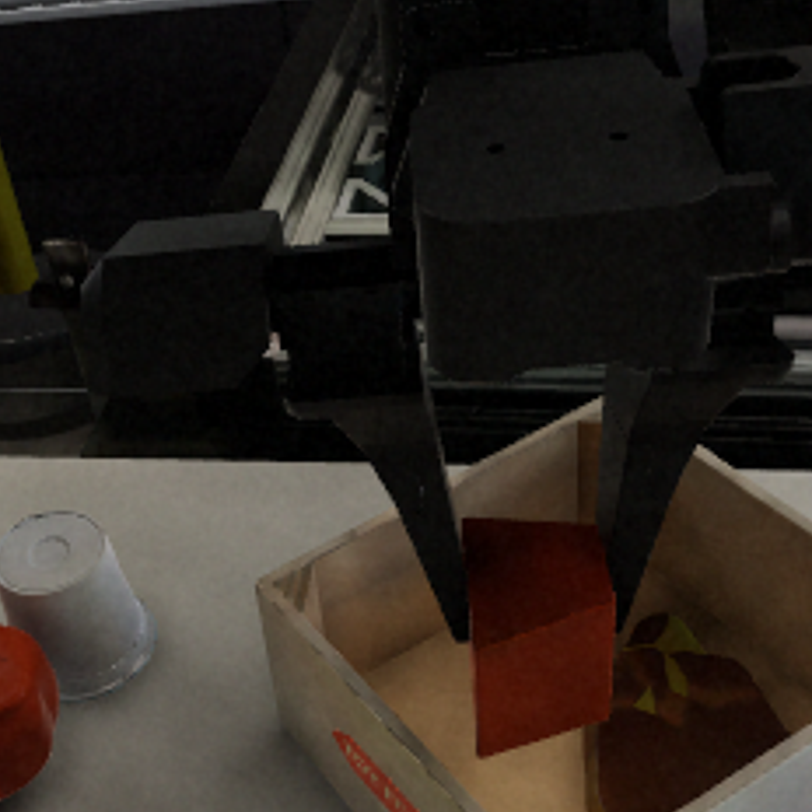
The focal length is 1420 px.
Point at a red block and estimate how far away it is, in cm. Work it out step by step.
Pixel: (544, 586)
Edge pixels: (535, 521), (548, 738)
Size in the image = sqrt((548 - 535)^2 + (738 - 521)^2) = 217 px
Actual size: about 5.1 cm
Depth = focal length * actual size / size in the image = 1420 * 5.1 / 217 = 33.4 cm
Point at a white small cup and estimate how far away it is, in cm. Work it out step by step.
Pixel: (36, 575)
Edge pixels: (23, 521), (119, 685)
Size in the image = sqrt((119 - 23)^2 + (685 - 521)^2) = 190 px
Actual size: about 6.1 cm
Depth = focal length * actual size / size in the image = 1420 * 6.1 / 190 = 45.6 cm
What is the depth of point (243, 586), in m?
0.49
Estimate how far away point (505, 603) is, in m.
0.32
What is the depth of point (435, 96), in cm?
25.5
